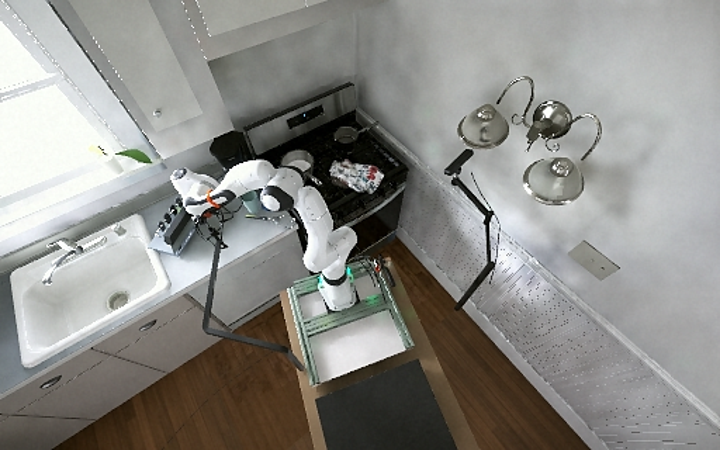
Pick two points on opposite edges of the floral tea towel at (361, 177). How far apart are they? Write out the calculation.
Real span ≈ 30.6 cm
Edges: (330, 169), (380, 182)
Span in the image = √((380 − 330)² + (182 − 169)²) = 52 px
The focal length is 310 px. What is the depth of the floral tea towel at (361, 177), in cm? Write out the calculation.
Distance = focal length × real span ÷ span in the image = 310 × 30.6 ÷ 52 = 182.4 cm
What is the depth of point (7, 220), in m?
1.429
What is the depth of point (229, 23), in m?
1.160
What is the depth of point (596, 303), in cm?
139.8
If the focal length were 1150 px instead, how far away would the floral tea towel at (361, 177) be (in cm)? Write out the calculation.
Distance = focal length × real span ÷ span in the image = 1150 × 30.6 ÷ 52 = 676.7 cm
